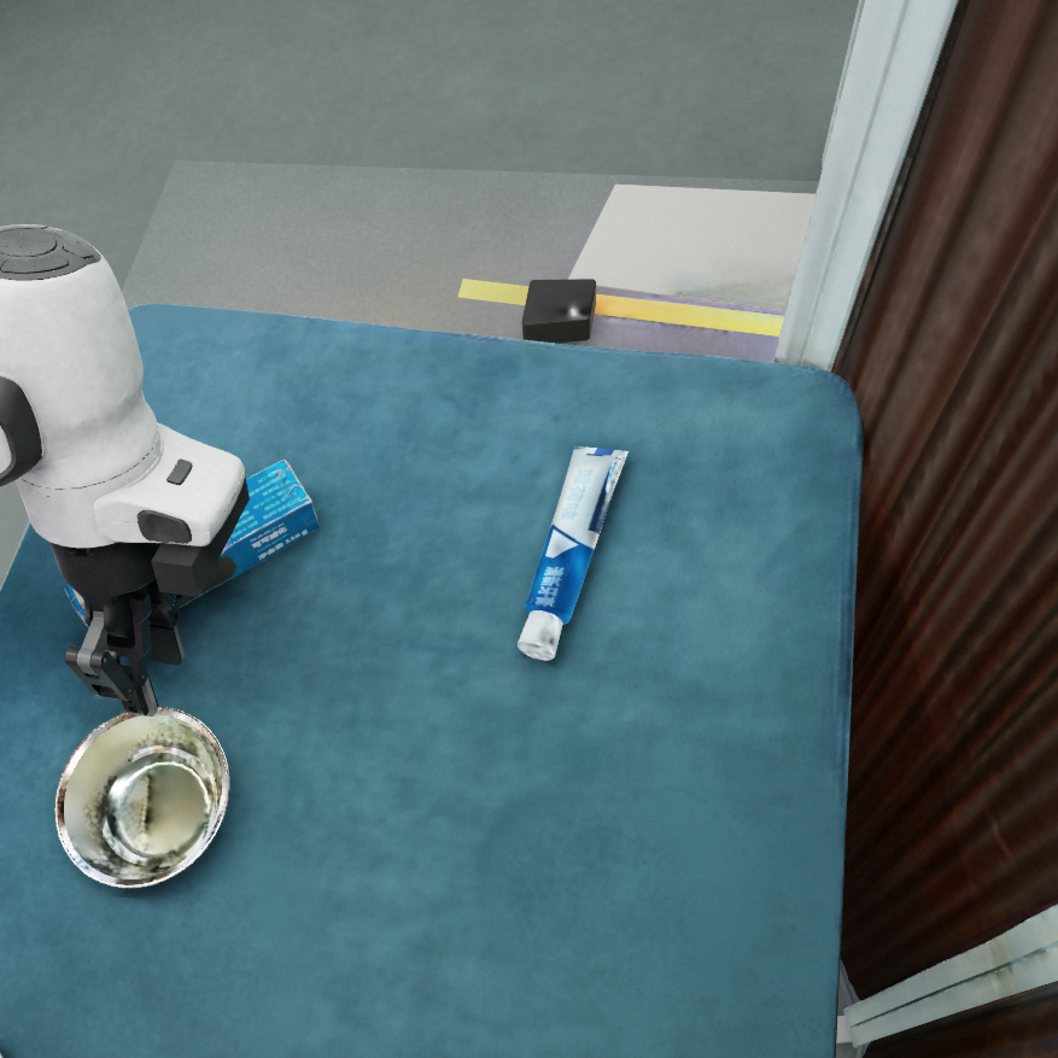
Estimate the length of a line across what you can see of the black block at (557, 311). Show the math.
Physical size ≈ 11.6 cm
Endpoints: (523, 311), (594, 311)
Apparent size = 594 − 523 = 71 px
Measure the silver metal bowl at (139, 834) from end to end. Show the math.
Physical size ≈ 12.8 cm
Endpoints: (74, 864), (209, 730)
Apparent size = √((209 − 74)² + (864 − 730)²) = 190 px
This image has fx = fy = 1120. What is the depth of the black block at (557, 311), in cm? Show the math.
Distance = focal length × physical size ÷ apparent size = 1120 × 11.6 ÷ 71 = 183.0 cm
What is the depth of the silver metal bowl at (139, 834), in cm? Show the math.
Distance = focal length × physical size ÷ apparent size = 1120 × 12.8 ÷ 190 = 75.5 cm
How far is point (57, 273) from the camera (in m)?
0.565
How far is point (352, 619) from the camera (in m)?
0.886
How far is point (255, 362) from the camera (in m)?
1.036
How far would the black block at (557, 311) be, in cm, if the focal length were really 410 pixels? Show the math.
Distance = focal length × physical size ÷ apparent size = 410 × 11.6 ÷ 71 = 67.0 cm
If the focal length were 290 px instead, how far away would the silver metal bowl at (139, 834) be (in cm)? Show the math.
Distance = focal length × physical size ÷ apparent size = 290 × 12.8 ÷ 190 = 19.5 cm
